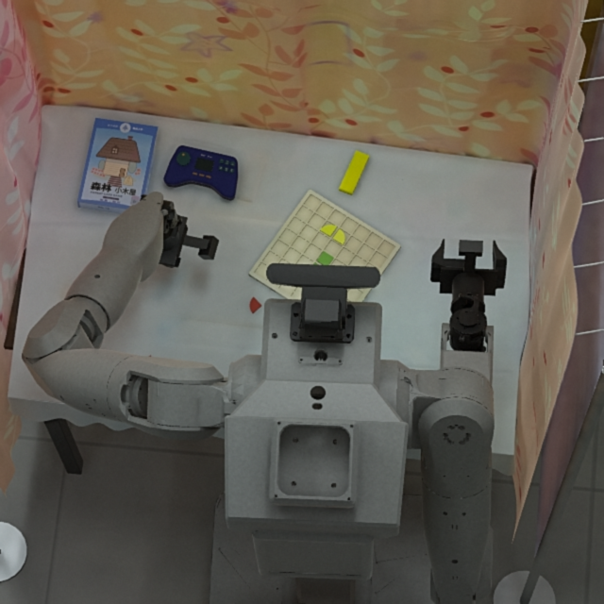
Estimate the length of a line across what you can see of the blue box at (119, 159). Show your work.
True span: about 19.2 cm
Endpoints: (109, 212), (127, 122)
Span in pixels = sqrt((127 - 109)^2 + (212 - 122)^2) = 92 px
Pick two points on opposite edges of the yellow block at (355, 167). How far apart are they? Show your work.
True span: about 9.5 cm
Endpoints: (344, 193), (362, 152)
Span in pixels = sqrt((362 - 344)^2 + (193 - 152)^2) = 45 px
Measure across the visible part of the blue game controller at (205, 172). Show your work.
True span: about 14.3 cm
Endpoints: (169, 164), (237, 180)
Span in pixels = sqrt((237 - 169)^2 + (180 - 164)^2) = 70 px
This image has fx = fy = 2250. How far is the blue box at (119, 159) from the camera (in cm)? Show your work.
Distance = focal length * true span / span in pixels = 2250 * 19.2 / 92 = 469.6 cm
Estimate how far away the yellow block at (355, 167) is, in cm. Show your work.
Distance = focal length * true span / span in pixels = 2250 * 9.5 / 45 = 475.0 cm
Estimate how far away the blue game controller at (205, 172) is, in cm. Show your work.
Distance = focal length * true span / span in pixels = 2250 * 14.3 / 70 = 459.6 cm
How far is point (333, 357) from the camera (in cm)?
348.9
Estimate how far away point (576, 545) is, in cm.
505.8
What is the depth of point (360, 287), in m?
3.448
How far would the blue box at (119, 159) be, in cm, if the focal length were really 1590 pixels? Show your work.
Distance = focal length * true span / span in pixels = 1590 * 19.2 / 92 = 331.8 cm
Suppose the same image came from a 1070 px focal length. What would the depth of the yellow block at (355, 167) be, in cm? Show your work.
Distance = focal length * true span / span in pixels = 1070 * 9.5 / 45 = 225.9 cm
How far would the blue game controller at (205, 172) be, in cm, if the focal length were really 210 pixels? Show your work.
Distance = focal length * true span / span in pixels = 210 * 14.3 / 70 = 42.9 cm
